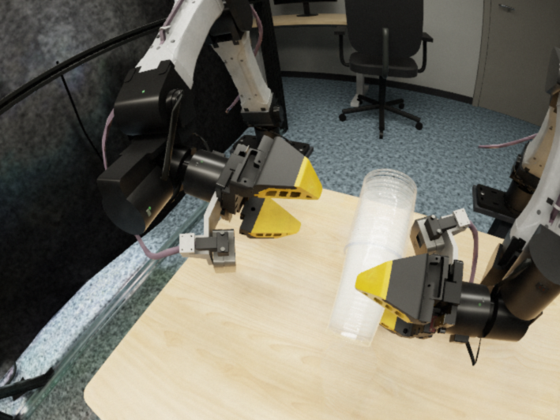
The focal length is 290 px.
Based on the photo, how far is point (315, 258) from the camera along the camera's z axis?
48.3 centimetres

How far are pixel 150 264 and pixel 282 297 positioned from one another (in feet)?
3.272

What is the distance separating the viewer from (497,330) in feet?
0.696

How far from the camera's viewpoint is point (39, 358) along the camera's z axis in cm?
87.7

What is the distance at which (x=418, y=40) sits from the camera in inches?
53.89

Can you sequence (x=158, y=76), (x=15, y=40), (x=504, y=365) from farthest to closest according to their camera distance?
(x=15, y=40) → (x=504, y=365) → (x=158, y=76)

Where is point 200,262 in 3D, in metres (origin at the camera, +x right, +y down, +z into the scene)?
(-0.145, 0.096, 0.500)

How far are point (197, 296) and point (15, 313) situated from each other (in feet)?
3.964

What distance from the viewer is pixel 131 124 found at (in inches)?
10.49

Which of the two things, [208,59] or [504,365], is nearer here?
[504,365]

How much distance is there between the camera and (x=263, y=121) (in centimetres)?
62.5

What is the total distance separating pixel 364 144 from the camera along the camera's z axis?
181.6 cm

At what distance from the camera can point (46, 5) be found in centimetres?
59.2

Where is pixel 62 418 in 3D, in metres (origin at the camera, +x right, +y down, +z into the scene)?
(-0.855, 0.856, 0.689)

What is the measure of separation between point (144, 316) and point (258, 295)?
200 mm

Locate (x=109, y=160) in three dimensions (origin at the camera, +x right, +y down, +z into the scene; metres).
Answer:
(-0.755, -0.227, 1.099)

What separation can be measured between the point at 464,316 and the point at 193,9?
0.466m

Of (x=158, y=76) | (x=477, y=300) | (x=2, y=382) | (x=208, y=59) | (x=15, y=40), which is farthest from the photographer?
(x=208, y=59)

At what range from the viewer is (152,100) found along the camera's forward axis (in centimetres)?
24.8

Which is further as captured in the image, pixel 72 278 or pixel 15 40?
pixel 72 278

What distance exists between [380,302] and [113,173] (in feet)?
0.912

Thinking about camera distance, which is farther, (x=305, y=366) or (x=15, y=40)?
(x=15, y=40)

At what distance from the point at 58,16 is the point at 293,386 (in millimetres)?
1319
